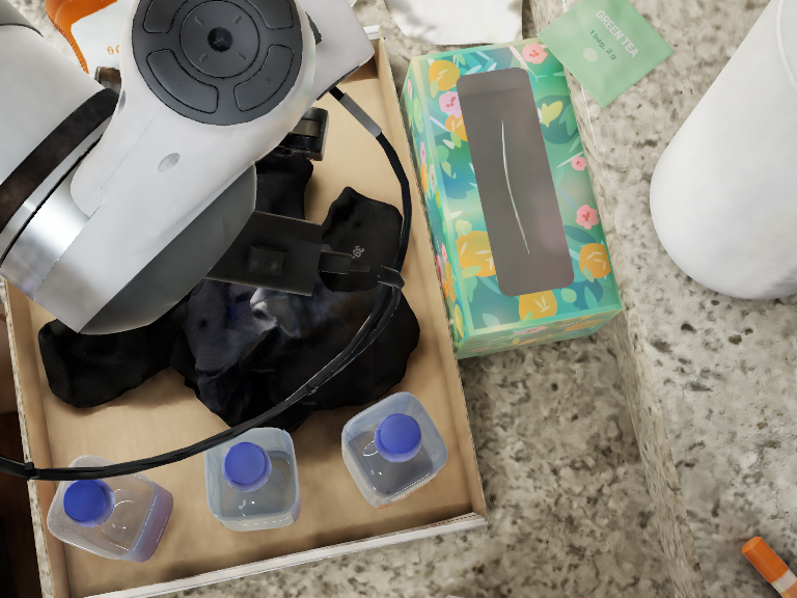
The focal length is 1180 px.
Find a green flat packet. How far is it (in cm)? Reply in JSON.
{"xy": [607, 56], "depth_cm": 88.8}
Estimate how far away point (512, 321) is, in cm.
86.6
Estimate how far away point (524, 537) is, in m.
0.925
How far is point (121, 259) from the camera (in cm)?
50.1
